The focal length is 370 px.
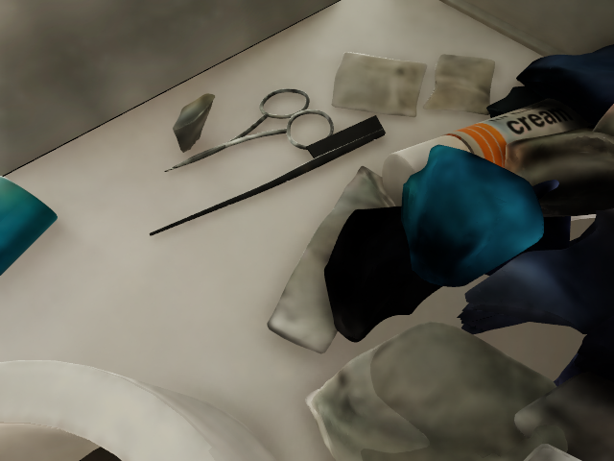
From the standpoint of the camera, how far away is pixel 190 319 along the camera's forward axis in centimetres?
15.0

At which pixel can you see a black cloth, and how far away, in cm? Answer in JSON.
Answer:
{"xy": [371, 241], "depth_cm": 14.5}

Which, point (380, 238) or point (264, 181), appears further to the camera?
point (264, 181)

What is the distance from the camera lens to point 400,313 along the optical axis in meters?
0.128

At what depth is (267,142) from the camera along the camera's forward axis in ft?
0.640

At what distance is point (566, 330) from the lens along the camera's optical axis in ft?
0.474

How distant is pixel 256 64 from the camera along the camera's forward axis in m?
0.226

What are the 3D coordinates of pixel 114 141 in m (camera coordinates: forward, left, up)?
(0.198, 0.104, 0.048)

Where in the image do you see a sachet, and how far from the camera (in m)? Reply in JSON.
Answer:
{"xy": [372, 89], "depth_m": 0.209}

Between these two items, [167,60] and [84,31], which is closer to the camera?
[84,31]

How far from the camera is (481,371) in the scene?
106 millimetres

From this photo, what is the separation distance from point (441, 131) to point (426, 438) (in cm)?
15.1

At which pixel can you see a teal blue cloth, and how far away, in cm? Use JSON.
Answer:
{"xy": [496, 208], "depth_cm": 11.1}

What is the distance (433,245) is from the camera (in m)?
0.124

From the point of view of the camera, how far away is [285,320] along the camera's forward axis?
13.9 centimetres

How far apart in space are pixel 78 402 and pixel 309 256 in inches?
3.82

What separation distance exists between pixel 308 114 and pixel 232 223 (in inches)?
3.09

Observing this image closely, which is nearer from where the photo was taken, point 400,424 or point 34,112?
point 400,424

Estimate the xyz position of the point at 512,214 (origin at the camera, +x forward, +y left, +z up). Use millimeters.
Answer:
(107, -60, 5)

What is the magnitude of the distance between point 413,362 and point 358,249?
0.160ft
